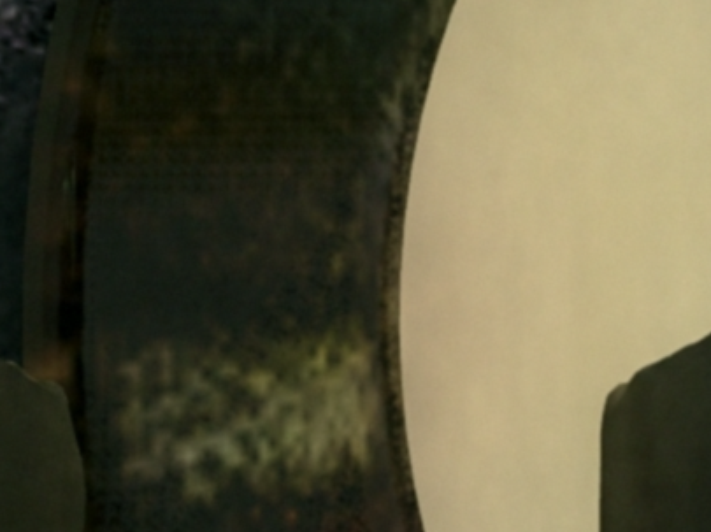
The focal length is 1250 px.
How far does the point at <502, 399> lie from the point of view of this shot? [centimetres] Reply in plain English. The depth is 13.4 cm.
What distance is the point at <594, 81> from the camera at? [centimetres] Reply in plain English. Approximately 14.1 cm.
From where this photo was taken, how far away is the point at <264, 139>? [centimetres] Reply in plain English. 10.6 cm.
Is the distance from the camera to the point at <532, 337> smaller than the distance from the camera to the point at <271, 492>? no
Is the separation between the point at <62, 367> and the camera under 4.4 cm? no
How far is the point at <7, 503> from where the picture was taken? [centimetres] Reply in plain English. That's 7.1 cm.
